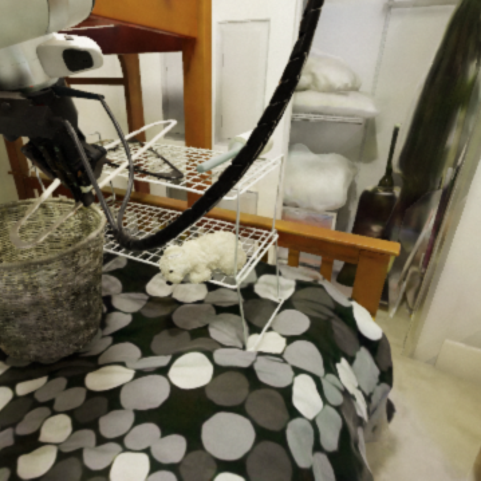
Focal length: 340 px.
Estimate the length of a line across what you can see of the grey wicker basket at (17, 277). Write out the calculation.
True span ≈ 33.0 cm
Edges: (14, 357), (20, 199)
Span in the image = √((20 − 14)² + (357 − 199)²) = 158 px
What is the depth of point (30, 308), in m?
0.594
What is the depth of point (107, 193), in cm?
127.3
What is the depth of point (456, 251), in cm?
149.1
